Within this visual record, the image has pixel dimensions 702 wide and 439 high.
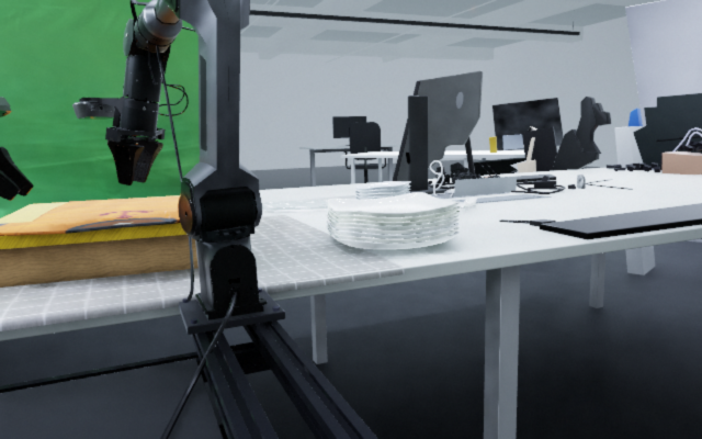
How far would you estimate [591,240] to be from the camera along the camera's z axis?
3.472ft

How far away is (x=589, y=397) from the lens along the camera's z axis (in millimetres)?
1946

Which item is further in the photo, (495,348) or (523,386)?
(523,386)

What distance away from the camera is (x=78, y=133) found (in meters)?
1.288

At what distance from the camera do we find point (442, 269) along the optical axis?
91.9 centimetres

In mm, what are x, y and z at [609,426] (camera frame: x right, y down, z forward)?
(847, 678, 1758)

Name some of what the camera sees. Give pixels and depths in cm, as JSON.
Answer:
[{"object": "plate", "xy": [344, 241], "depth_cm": 100.4}, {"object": "bowl", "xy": [387, 183], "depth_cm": 137.6}, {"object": "monitor stand", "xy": [418, 156], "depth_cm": 187.8}, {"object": "flat black panel", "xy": [597, 226], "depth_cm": 113.1}]

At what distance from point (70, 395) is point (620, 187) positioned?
1928 millimetres

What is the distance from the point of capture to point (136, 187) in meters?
1.358

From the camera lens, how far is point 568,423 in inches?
70.22

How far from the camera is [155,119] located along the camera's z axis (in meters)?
0.887

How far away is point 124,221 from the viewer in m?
0.881

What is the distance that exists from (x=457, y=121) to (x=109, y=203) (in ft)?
4.509

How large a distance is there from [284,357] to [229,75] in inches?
13.22

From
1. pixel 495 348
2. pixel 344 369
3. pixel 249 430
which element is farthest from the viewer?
pixel 344 369

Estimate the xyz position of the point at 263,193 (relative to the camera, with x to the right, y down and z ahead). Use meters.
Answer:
(-0.333, -0.099, 2.049)

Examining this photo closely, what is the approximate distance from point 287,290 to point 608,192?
1408mm

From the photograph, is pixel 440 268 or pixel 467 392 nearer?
pixel 440 268
